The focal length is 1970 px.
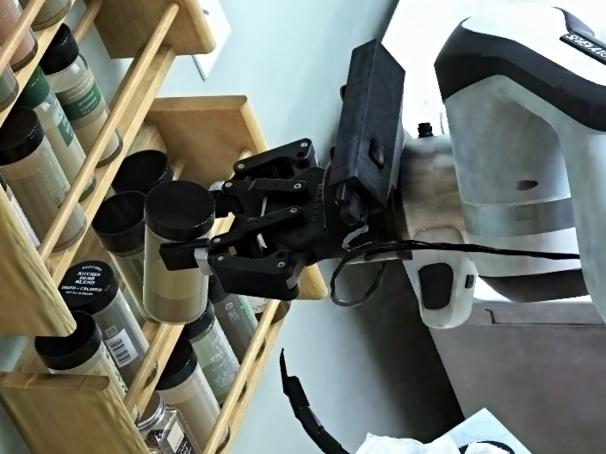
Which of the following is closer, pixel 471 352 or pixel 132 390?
pixel 132 390

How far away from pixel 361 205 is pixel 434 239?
88 mm

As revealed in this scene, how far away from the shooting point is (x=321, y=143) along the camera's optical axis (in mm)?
1984

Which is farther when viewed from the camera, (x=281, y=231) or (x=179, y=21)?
(x=179, y=21)

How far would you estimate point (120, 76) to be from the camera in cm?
162.7

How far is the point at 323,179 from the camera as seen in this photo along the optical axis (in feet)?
4.506

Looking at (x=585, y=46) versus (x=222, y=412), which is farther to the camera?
(x=222, y=412)

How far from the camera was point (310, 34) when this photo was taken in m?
1.960

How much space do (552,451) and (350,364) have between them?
0.247 m

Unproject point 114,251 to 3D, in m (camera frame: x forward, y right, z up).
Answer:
(1.525, -0.147, -0.019)

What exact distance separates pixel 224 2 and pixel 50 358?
0.486m

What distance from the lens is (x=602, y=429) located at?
205.7cm

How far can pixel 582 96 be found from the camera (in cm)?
104.7

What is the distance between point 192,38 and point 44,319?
0.307 metres

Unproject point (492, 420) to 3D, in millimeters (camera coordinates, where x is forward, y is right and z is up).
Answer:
(1670, 161, -165)

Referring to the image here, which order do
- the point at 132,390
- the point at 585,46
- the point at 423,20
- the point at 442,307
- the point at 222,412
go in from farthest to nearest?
1. the point at 423,20
2. the point at 222,412
3. the point at 132,390
4. the point at 442,307
5. the point at 585,46

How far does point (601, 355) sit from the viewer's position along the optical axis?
6.476 ft

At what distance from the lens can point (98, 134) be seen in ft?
4.755

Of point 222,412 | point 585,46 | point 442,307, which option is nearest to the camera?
point 585,46

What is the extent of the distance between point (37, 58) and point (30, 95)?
27mm

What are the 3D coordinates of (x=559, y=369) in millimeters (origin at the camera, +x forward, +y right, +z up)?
(2009, 262, -145)

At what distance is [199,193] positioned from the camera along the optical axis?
1.383 meters

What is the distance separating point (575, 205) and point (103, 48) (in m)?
0.657
